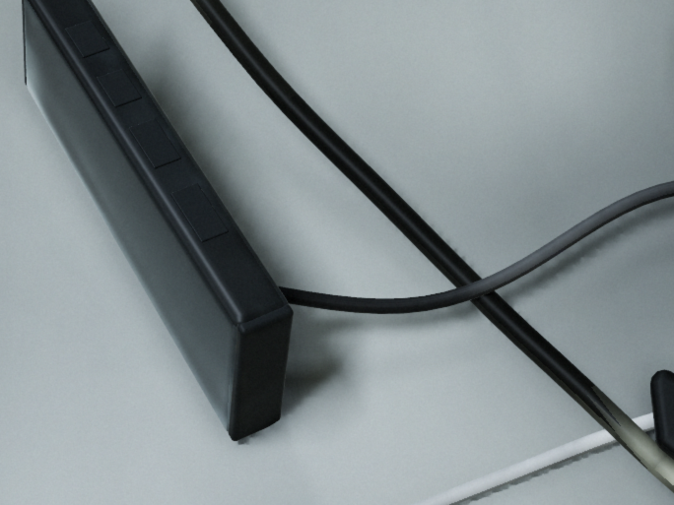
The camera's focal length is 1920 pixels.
The distance from the camera to the point at x=292, y=432 is 43.2 cm.
The distance separating the small hub at x=141, y=202 and the point at x=292, y=432 is roughly 6.2 cm.
The distance separating the point at x=528, y=483 and the point at x=175, y=179 is roughly 10.1 cm.
The camera sees the small hub at x=141, y=202 at a depth of 41.7 cm.
The estimated distance from the point at x=28, y=163 to the point at x=468, y=319 is 11.5 cm.
The estimated distance from the point at x=130, y=116 to the point at x=303, y=460 is 8.5 cm.
